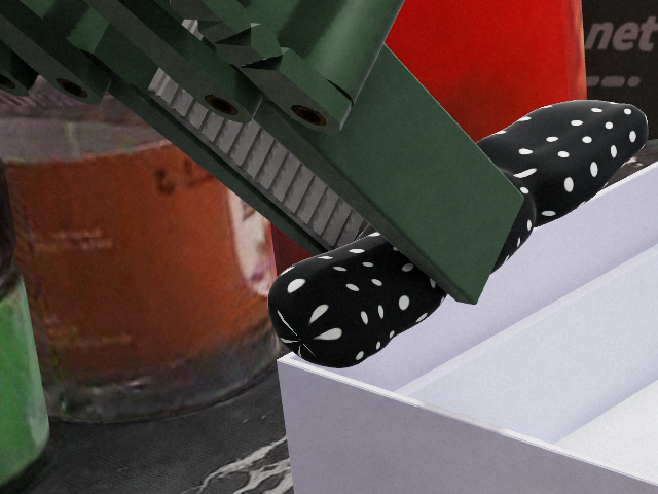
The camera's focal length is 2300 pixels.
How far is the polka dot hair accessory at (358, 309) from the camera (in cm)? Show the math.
True size ≈ 2.1 cm
Endpoints: (320, 254), (384, 346)
Size in the image = √((384 - 320)² + (346 - 254)²) = 112 px
Depth = focal length × true size / size in the image = 2300 × 2.1 / 112 = 43.1 cm
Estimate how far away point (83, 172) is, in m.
0.585
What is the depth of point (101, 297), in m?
0.599
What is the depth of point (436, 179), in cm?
41.0
